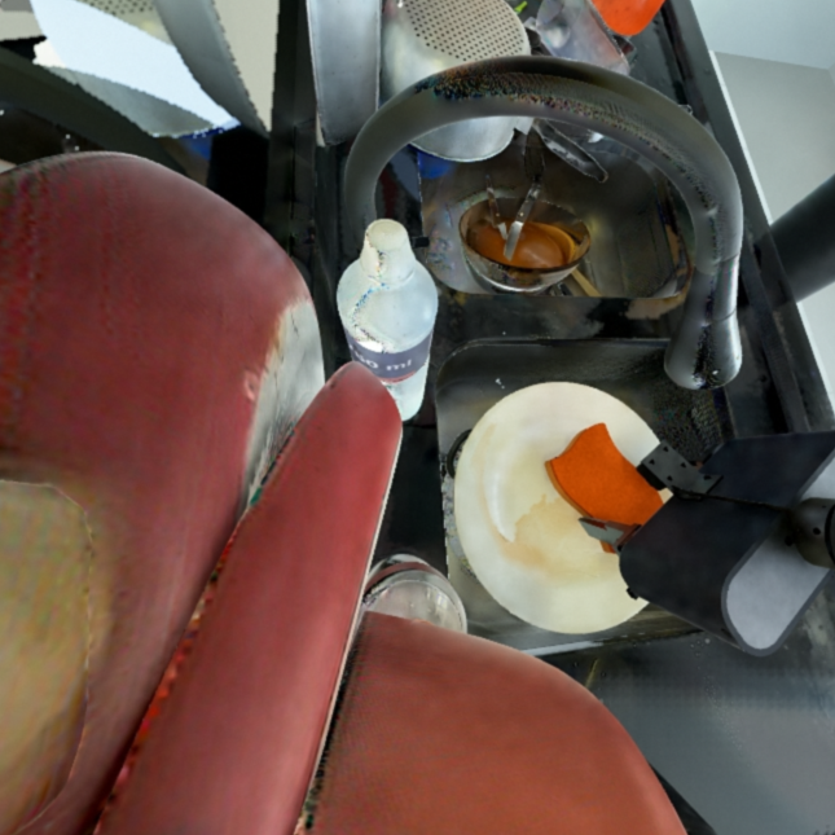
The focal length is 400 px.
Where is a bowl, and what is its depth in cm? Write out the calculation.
Position in the image: (552, 229)
Edge pixels: (462, 244), (590, 244)
Span in pixels = 590 - 462 = 128 px
Actual span ≈ 18.6 cm
Depth = focal length · actual span / span in pixels = 400 · 18.6 / 128 = 58.1 cm
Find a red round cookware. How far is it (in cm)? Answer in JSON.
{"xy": [216, 777], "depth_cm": 4.8}
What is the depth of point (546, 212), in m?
0.623
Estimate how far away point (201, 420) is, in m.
0.058
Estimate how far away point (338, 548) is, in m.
0.070
